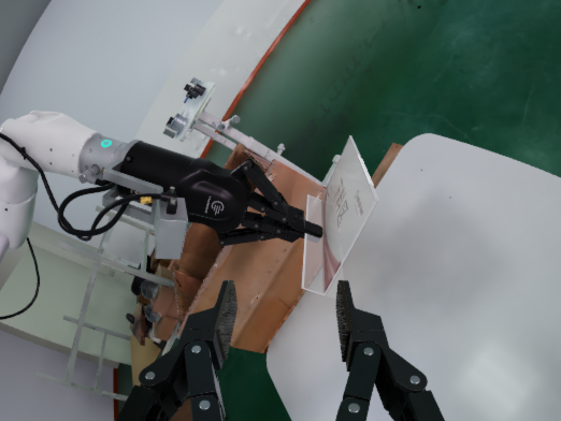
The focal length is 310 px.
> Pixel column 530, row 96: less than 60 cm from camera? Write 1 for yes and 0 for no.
0
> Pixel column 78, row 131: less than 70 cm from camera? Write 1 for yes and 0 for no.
1
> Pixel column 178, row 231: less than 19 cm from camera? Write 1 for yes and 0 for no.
0
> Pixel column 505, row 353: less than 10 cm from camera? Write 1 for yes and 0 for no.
0
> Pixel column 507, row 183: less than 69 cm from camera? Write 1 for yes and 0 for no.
1
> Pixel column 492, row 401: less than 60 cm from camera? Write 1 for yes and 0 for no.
1
